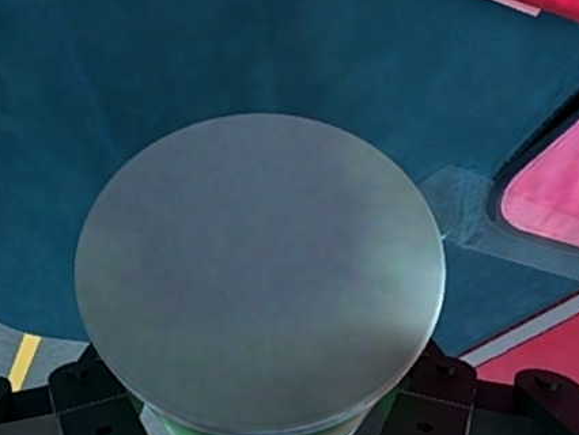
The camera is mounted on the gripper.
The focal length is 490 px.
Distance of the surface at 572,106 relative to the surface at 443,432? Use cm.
24.9 centimeters.
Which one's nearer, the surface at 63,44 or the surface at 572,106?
The surface at 63,44.
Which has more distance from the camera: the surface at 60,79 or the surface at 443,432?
The surface at 60,79.
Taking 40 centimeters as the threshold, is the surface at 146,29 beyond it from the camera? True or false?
False.
